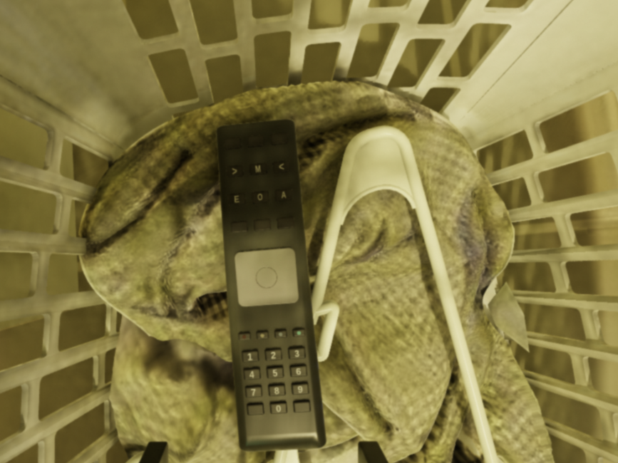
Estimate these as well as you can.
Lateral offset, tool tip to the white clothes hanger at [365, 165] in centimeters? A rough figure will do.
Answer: Right by 6 cm.
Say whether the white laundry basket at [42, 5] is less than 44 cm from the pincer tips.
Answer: Yes.
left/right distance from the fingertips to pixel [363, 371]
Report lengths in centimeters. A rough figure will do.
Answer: Right by 7 cm.
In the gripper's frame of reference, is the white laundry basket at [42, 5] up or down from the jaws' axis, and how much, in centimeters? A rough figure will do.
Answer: Up by 19 cm.
